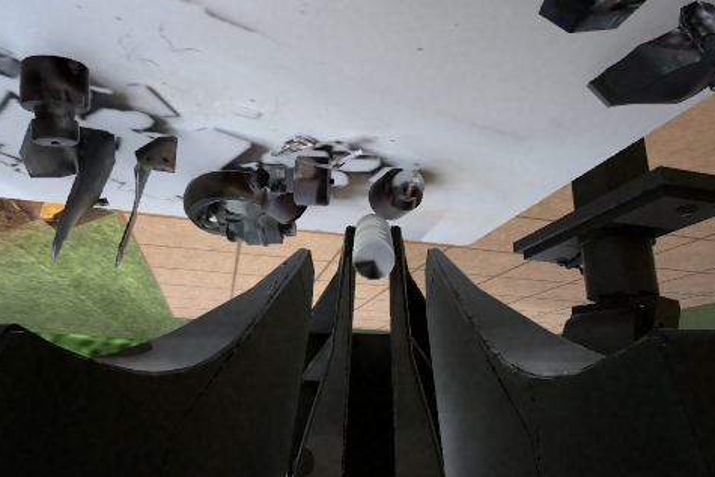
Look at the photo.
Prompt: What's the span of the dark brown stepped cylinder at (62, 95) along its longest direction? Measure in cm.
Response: 4.8 centimetres

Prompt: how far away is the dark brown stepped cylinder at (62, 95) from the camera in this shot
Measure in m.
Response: 0.283 metres

